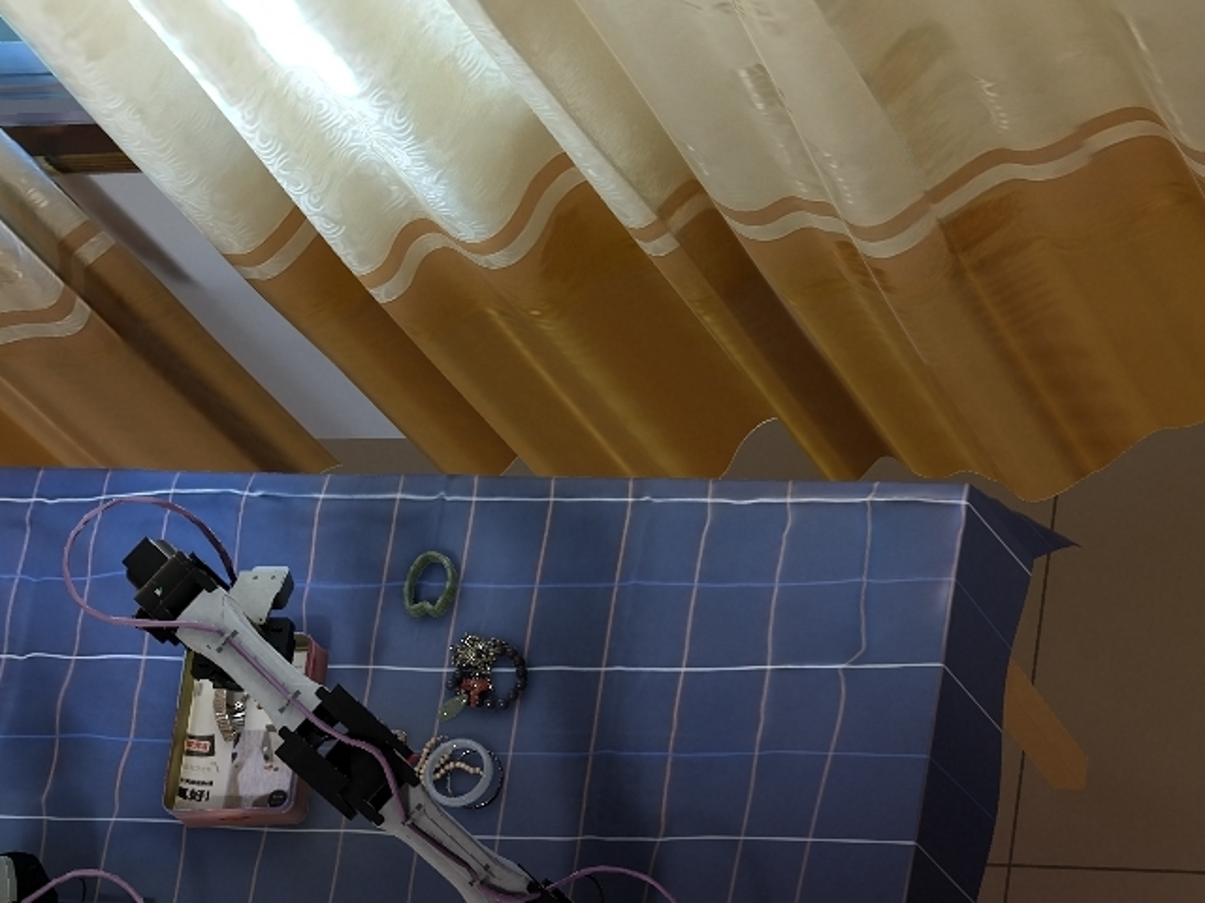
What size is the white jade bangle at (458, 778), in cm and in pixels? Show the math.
Physical size ≈ 7.5 cm
Edges: (458, 739), (458, 807)
Size in the image = 807 - 739 = 68 px
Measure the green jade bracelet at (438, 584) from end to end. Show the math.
Physical size ≈ 6.0 cm
Edges: (405, 584), (457, 584)
Size in the image = 457 - 405 = 52 px
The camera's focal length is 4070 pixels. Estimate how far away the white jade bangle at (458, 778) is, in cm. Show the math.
Distance from the camera = focal length * physical size / size in the image = 4070 * 7.5 / 68 = 448.9 cm
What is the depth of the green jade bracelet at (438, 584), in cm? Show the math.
Distance from the camera = focal length * physical size / size in the image = 4070 * 6.0 / 52 = 469.6 cm
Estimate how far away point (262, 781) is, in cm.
442.3
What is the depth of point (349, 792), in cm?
390.7
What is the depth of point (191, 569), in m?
3.97
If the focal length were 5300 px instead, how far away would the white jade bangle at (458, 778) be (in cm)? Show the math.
Distance from the camera = focal length * physical size / size in the image = 5300 * 7.5 / 68 = 584.6 cm
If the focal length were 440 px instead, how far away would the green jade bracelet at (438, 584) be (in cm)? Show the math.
Distance from the camera = focal length * physical size / size in the image = 440 * 6.0 / 52 = 50.8 cm
